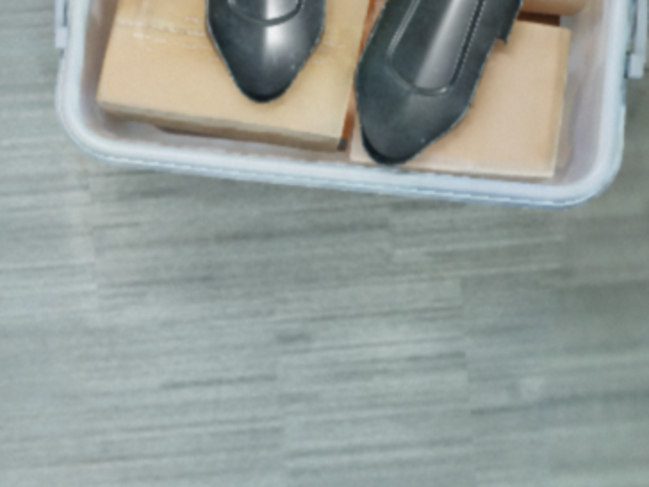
> I want to know how far the spot at pixel (25, 145) is from the camera. Round it. Tell me briefly.
Looks like 3.3 m.
> Which one is deeper in the image, the spot at pixel (576, 197) or the spot at pixel (66, 330)? Tell me briefly.
The spot at pixel (66, 330) is deeper.
> Estimate the distance from the camera to the spot at pixel (170, 321). Round it. Tell me briefly.
The depth is 3.3 m.
